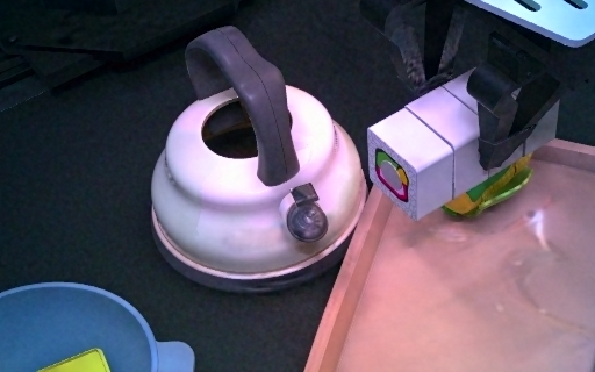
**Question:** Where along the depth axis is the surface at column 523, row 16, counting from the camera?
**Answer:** 18.0 in or so.

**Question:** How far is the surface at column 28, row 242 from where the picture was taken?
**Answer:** The depth is 27.2 in.

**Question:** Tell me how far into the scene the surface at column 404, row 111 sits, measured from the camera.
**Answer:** Roughly 22.1 in from the viewpoint.

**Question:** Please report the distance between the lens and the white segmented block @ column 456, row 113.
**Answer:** Looks like 21.9 in.

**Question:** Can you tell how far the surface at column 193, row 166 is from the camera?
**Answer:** Roughly 24.7 in.

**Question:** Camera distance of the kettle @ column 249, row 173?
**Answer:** Close to 24.3 in.

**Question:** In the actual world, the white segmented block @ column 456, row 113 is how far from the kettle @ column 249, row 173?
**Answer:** I get 4.8 in.

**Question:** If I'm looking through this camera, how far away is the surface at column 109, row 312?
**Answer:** Close to 23.4 in.

